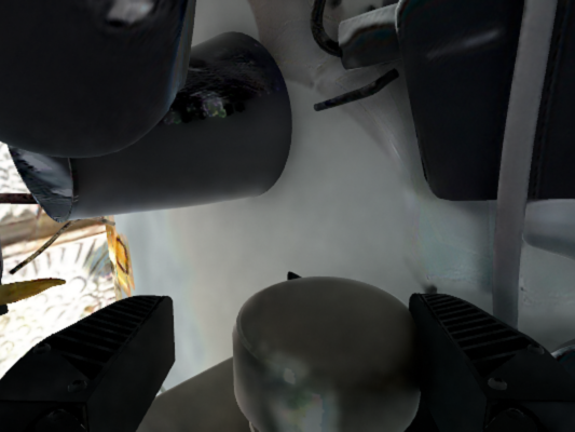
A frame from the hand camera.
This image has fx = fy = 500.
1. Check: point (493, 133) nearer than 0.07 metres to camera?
No
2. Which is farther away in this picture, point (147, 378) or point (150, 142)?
The farther one is point (150, 142).
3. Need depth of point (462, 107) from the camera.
I'd say 0.148 metres.
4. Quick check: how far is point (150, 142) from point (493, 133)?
I'd say 0.123 metres.
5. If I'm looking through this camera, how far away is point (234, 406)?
Close to 0.188 metres.
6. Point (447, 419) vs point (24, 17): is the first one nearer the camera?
No
